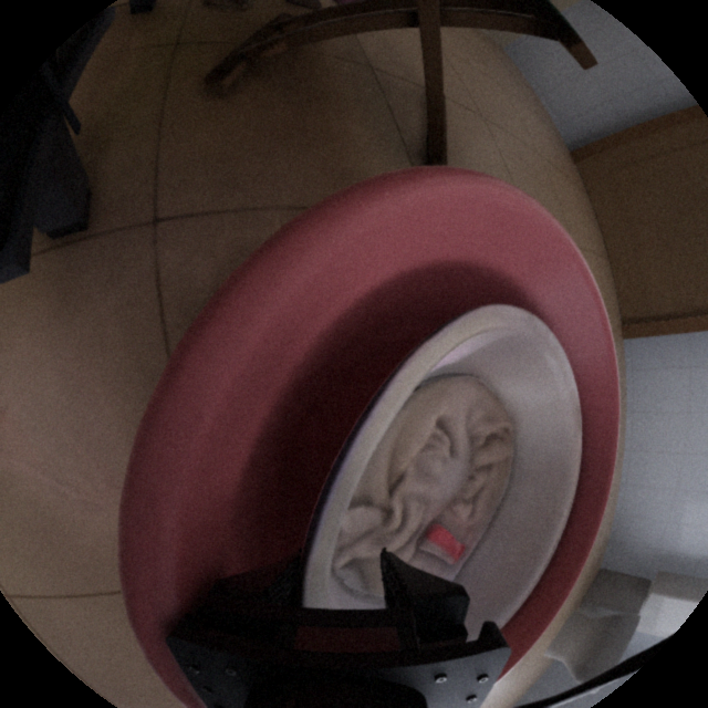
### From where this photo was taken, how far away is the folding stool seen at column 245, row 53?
About 19.4 centimetres.

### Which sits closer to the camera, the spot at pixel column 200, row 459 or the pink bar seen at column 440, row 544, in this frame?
The spot at pixel column 200, row 459.

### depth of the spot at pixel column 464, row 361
About 26.4 centimetres.

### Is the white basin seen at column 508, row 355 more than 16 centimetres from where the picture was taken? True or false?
True.

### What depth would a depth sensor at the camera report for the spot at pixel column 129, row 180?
About 17.2 centimetres.

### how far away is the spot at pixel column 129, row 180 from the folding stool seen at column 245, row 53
About 21.0 centimetres.

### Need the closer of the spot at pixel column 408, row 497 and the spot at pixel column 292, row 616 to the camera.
The spot at pixel column 292, row 616.

